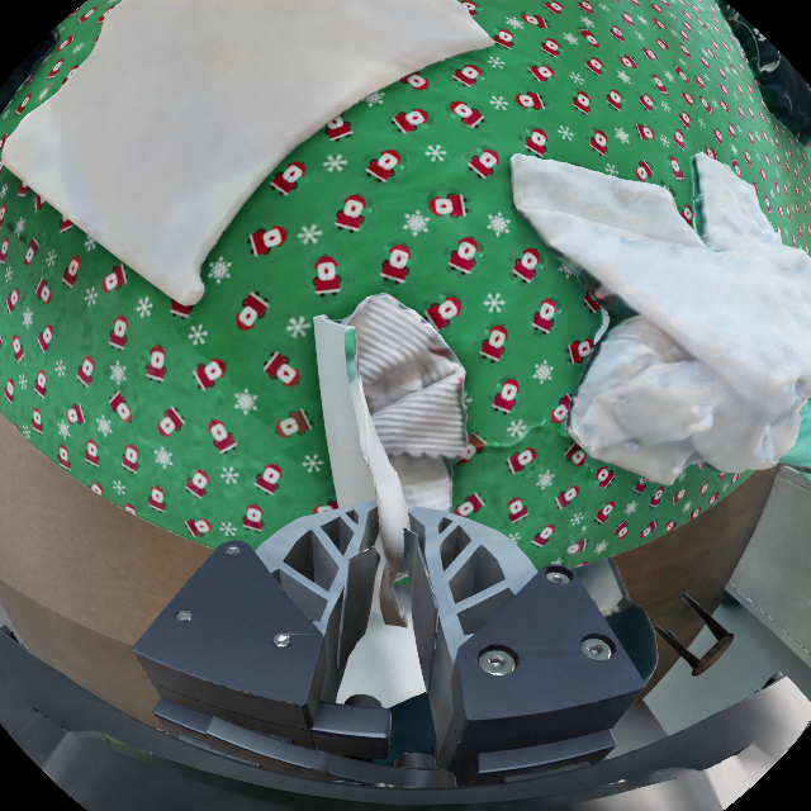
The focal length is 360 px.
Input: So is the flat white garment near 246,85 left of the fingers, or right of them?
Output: Left.
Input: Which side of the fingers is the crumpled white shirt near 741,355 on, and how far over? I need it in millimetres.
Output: Right 189mm.
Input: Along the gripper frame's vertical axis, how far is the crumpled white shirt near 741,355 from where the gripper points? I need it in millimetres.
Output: Up 65mm.
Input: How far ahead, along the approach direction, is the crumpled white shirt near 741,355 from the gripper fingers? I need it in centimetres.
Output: Approximately 3.0cm.
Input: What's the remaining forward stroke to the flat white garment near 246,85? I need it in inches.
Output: Approximately 2.3in.
